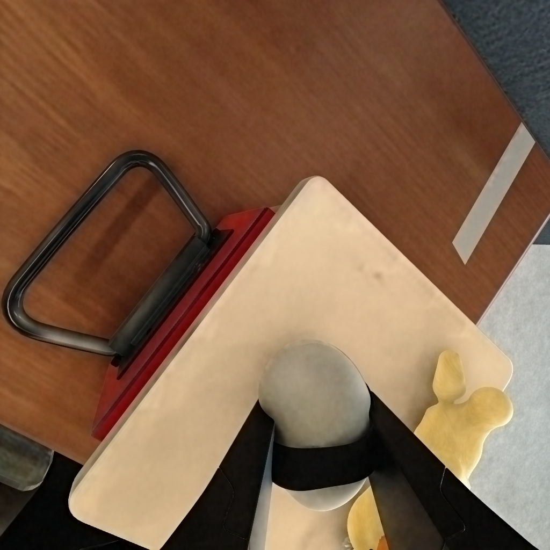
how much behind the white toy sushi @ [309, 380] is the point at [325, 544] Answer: About 0.061m
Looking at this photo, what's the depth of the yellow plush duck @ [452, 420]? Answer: About 0.152m
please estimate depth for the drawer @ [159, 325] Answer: About 0.164m
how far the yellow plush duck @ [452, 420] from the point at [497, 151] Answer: About 0.245m
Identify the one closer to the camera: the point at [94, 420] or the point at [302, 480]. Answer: The point at [302, 480]
